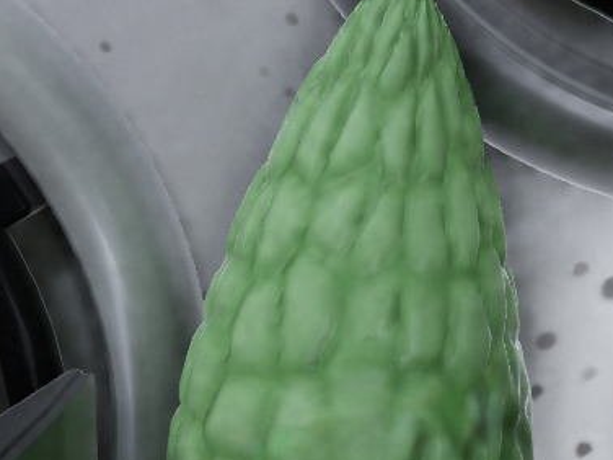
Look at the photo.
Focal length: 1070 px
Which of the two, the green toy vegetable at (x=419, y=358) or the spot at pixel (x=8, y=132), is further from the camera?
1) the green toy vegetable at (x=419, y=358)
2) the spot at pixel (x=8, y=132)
2
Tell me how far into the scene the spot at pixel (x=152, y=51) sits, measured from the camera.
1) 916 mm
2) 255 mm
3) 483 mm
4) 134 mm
4
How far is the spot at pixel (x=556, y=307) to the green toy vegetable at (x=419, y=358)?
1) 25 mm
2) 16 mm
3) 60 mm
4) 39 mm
4
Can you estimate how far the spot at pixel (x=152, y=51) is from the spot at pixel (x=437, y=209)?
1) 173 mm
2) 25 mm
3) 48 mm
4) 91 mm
3
